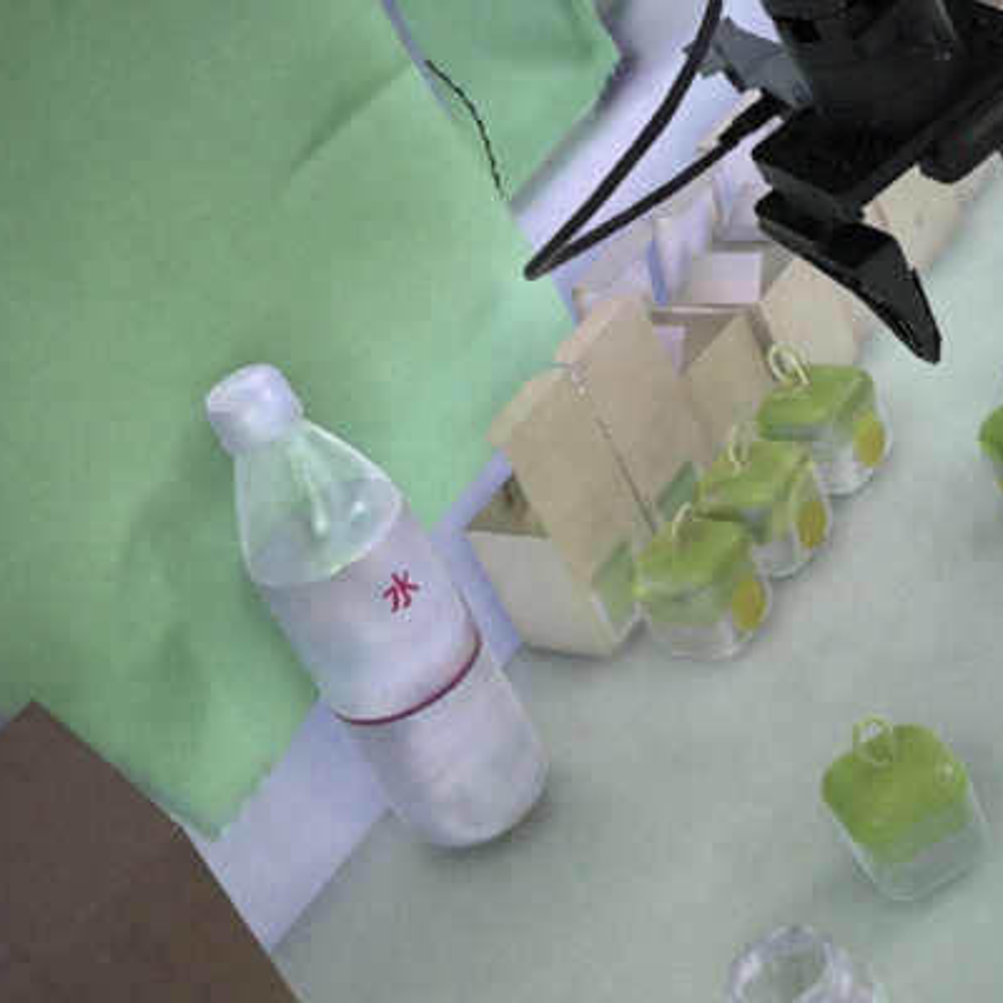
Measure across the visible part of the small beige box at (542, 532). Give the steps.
Real span ~ 7.1 cm
Edges: (481, 565), (631, 486)
Apparent span = sqrt((631 - 481)**2 + (565 - 486)**2) = 170 px
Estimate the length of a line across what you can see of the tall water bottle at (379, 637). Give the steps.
Real span ~ 6.4 cm
Edges: (313, 678), (458, 589)
Apparent span = sqrt((458 - 313)**2 + (678 - 589)**2) = 170 px
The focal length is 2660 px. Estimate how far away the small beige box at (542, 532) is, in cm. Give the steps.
Distance = focal length * real span / apparent span = 2660 * 7.1 / 170 = 111.1 cm
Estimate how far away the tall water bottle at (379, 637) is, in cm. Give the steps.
Distance = focal length * real span / apparent span = 2660 * 6.4 / 170 = 100.1 cm
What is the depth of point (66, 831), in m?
0.770
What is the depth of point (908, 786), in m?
0.909
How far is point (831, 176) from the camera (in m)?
0.950
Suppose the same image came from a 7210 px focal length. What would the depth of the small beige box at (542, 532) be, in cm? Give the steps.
Distance = focal length * real span / apparent span = 7210 * 7.1 / 170 = 301.1 cm
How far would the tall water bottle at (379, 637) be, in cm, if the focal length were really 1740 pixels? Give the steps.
Distance = focal length * real span / apparent span = 1740 * 6.4 / 170 = 65.5 cm
